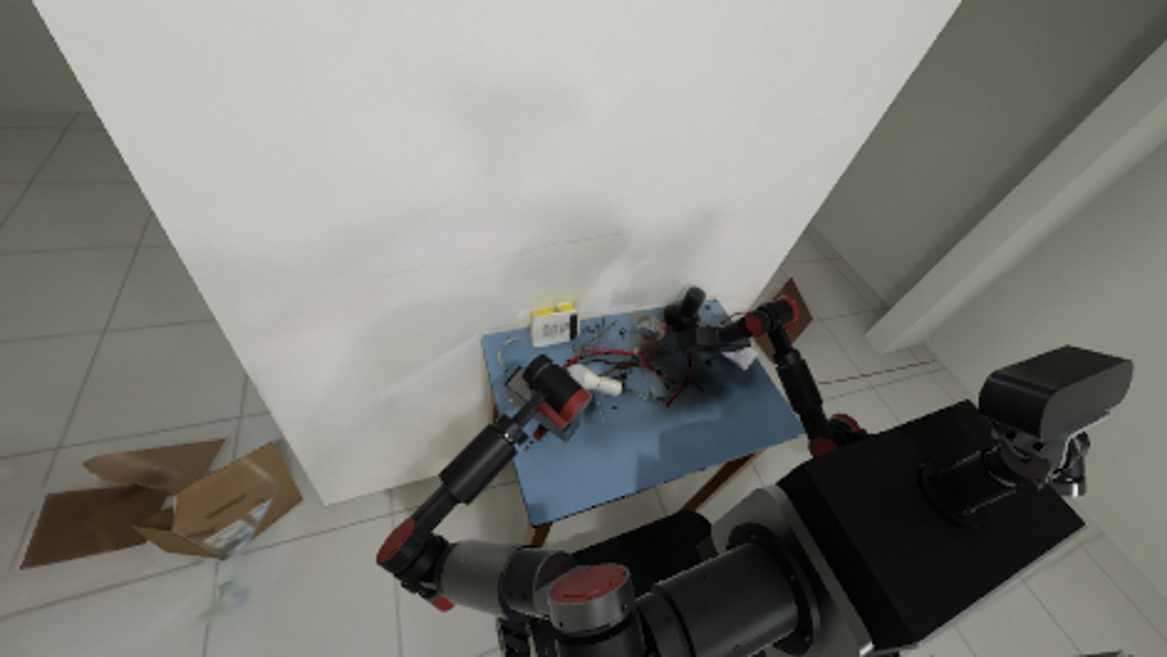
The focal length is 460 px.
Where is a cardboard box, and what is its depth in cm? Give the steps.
Pixel: (95, 526)
Edge pixels: (158, 449), (163, 549)
Size in pixels = √((163 - 158)² + (549 - 449)²) = 100 px
Real size ≈ 26.9 cm
Depth = focal length · real size / size in pixels = 460 · 26.9 / 100 = 123.7 cm
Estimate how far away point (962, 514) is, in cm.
46.4
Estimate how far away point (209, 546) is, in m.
1.261
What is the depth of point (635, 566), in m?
1.269
